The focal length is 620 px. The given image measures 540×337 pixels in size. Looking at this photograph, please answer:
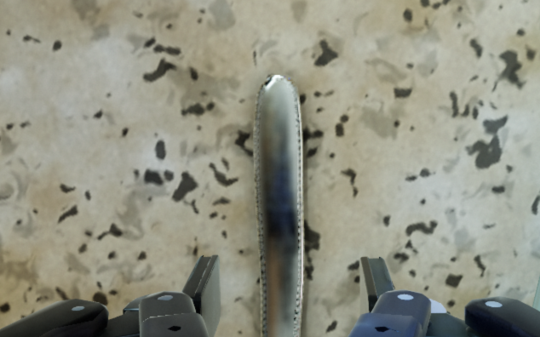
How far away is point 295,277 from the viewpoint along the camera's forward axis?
21.5 centimetres

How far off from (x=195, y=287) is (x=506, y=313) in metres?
0.075

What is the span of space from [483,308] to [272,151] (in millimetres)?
98

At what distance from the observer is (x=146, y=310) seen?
0.444ft

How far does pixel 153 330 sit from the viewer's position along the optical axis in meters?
0.113

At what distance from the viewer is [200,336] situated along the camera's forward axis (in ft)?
0.358

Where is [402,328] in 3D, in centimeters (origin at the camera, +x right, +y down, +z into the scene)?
(2.4, 2.9, 11.1)

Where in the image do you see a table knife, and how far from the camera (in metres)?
(283, 214), 0.212 metres

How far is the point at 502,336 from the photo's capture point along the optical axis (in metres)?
0.122

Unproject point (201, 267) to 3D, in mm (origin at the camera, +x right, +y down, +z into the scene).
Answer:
(-19, 28, 174)

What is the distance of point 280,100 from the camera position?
0.678 ft

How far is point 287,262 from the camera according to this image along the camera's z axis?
0.214 metres

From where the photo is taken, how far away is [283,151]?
0.209 meters
